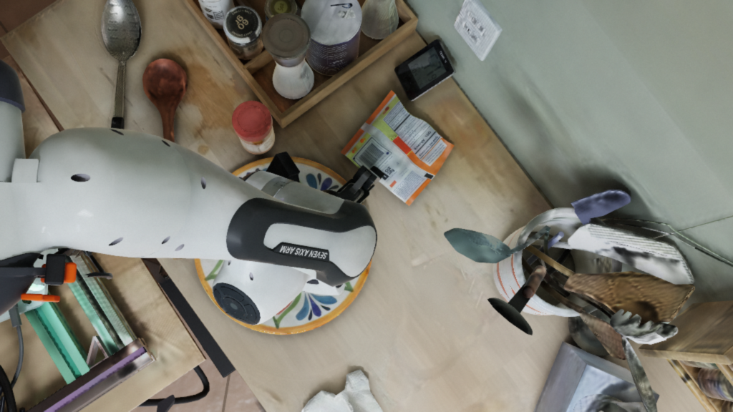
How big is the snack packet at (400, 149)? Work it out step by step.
Physical span ~ 13.3 cm
Endpoints: (365, 121), (433, 176)
Span in pixels = sqrt((433 - 365)**2 + (176 - 121)**2) = 87 px
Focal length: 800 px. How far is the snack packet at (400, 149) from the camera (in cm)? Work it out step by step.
Depth = focal length * physical span / span in pixels = 800 * 13.3 / 87 = 122.3 cm
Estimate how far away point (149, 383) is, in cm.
122.9
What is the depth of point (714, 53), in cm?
66.9
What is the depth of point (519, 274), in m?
1.042
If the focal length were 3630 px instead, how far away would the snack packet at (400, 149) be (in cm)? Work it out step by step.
Depth = focal length * physical span / span in pixels = 3630 * 13.3 / 87 = 554.9 cm
